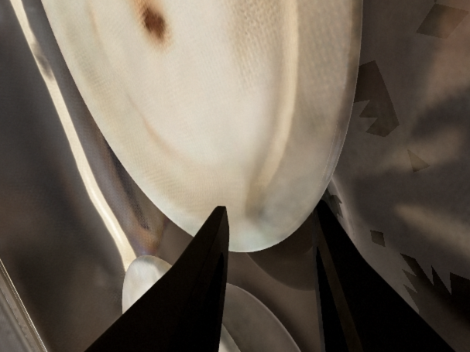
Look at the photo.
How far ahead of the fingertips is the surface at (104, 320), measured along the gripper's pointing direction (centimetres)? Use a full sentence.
Projected onto the approach axis, the distance from the fingertips to the surface at (104, 320) comes to 3.9cm.
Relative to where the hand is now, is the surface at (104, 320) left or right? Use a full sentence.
With the gripper as reference, the surface at (104, 320) sits to the left.
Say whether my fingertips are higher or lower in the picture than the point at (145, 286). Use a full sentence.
In the picture, the fingertips appear higher than the point at (145, 286).
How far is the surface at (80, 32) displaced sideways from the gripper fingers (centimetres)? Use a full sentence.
Laterally, the surface at (80, 32) lies away from the gripper tips by 10.1cm to the left.
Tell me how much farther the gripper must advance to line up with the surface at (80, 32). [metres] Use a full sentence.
The approach-axis offset between the TCP and the surface at (80, 32) is 0.108m.
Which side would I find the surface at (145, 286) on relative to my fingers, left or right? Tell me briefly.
The surface at (145, 286) lies to the gripper's left.
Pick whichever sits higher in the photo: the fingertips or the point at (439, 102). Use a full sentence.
The point at (439, 102) is higher in the photo.
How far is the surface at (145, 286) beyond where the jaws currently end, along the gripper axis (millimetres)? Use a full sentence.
Projected onto the approach axis, the distance from the fingertips to the surface at (145, 286) comes to 17mm.
